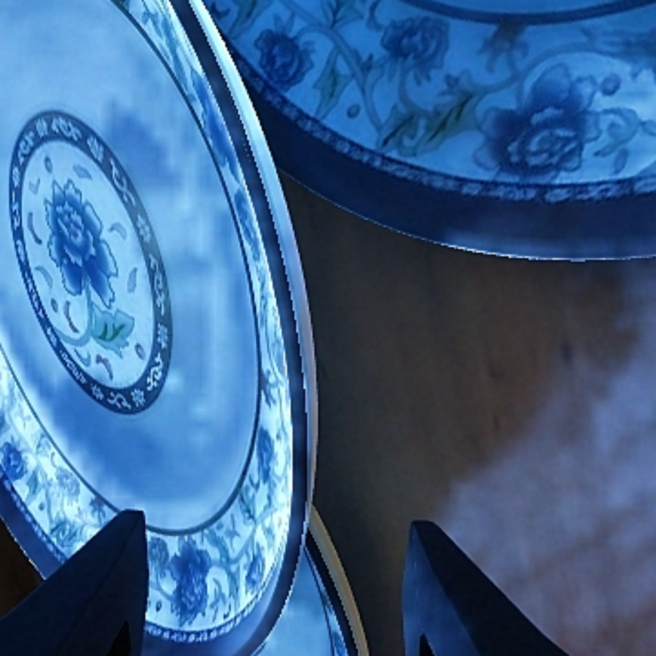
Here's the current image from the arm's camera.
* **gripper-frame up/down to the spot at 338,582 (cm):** down 3.9
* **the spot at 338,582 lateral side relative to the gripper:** right
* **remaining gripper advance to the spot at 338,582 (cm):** 3.4
